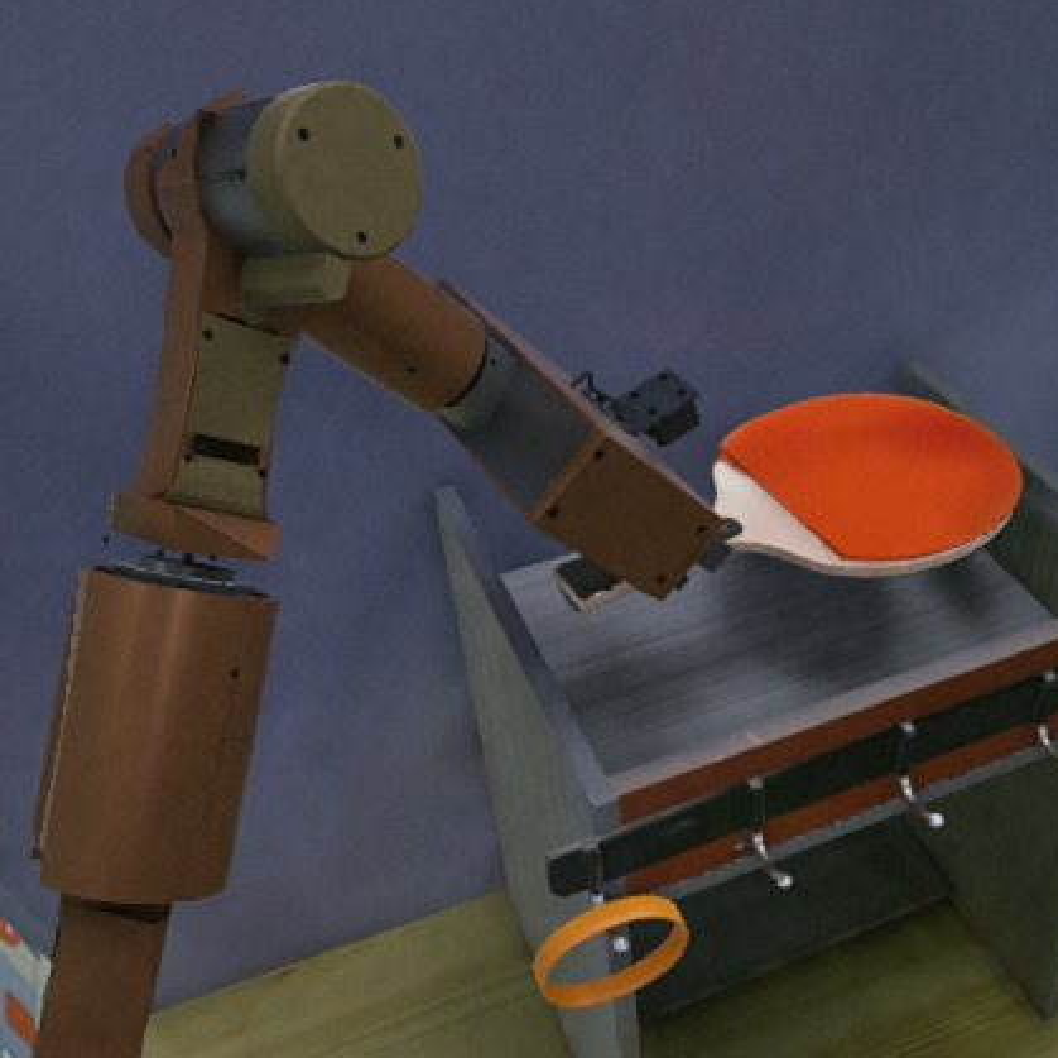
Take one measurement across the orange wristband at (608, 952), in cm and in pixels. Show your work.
Physical size: about 6.9 cm
Opposite edges: (540, 986), (681, 916)
Size in the image = sqrt((681 - 540)^2 + (986 - 916)^2) = 157 px
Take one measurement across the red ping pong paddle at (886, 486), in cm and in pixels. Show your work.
Physical size: about 16.1 cm
Opposite edges: (715, 486), (1022, 486)
Size in the image = 1022 - 715 = 307 px
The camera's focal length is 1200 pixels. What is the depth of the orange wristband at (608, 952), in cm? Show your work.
Distance = focal length * physical size / size in the image = 1200 * 6.9 / 157 = 52.7 cm
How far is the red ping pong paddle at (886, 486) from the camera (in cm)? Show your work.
Distance = focal length * physical size / size in the image = 1200 * 16.1 / 307 = 62.9 cm
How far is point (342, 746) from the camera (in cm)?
78.7
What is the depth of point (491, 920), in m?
0.935
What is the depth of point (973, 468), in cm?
64.4
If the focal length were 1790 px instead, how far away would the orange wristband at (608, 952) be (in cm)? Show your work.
Distance = focal length * physical size / size in the image = 1790 * 6.9 / 157 = 78.7 cm
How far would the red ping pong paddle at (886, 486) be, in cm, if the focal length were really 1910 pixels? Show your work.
Distance = focal length * physical size / size in the image = 1910 * 16.1 / 307 = 100.2 cm
